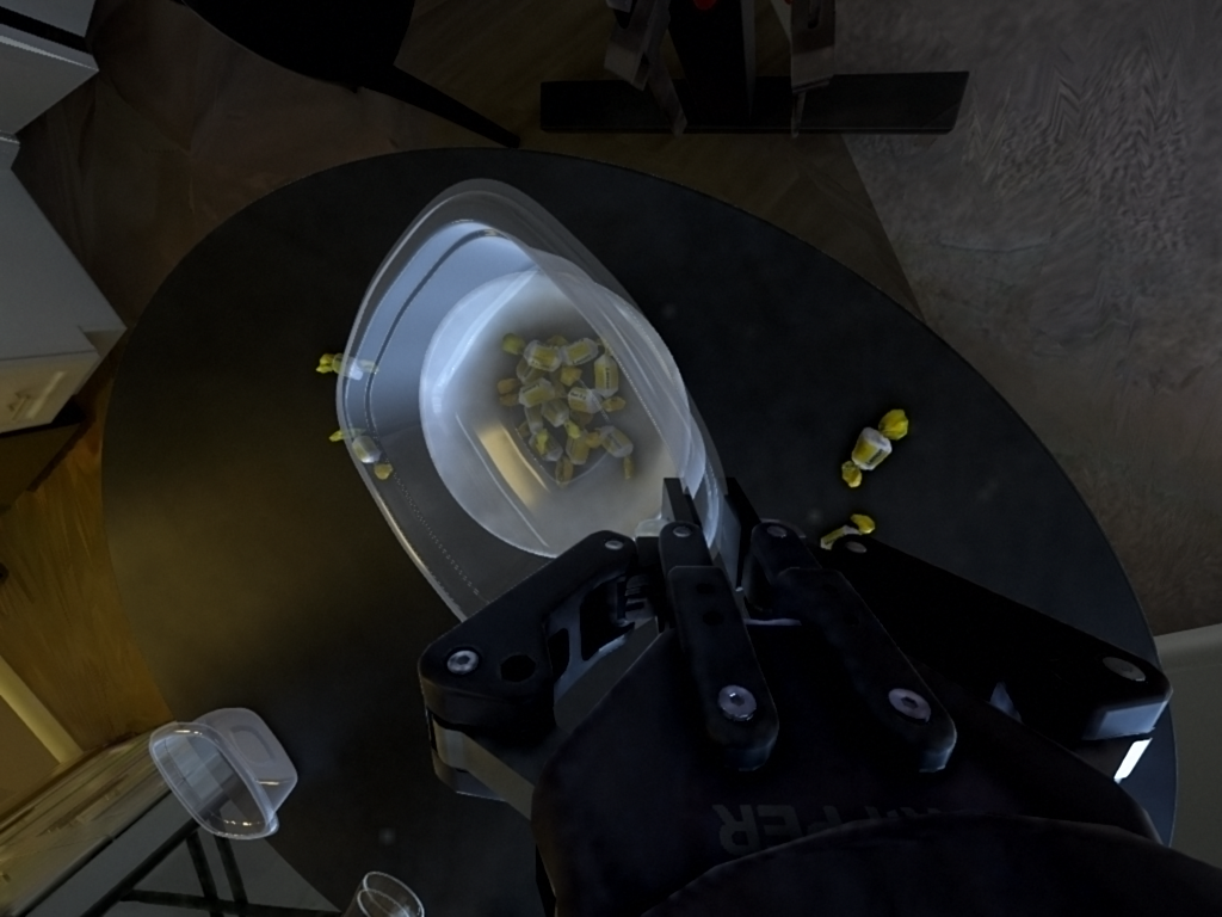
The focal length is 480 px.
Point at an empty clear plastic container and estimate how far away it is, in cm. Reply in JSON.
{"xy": [242, 773], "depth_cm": 54.9}
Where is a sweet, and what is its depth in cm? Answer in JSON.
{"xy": [895, 424], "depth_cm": 27.3}
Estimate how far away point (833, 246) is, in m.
0.890
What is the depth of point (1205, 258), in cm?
74.9
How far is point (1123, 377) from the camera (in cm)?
82.6
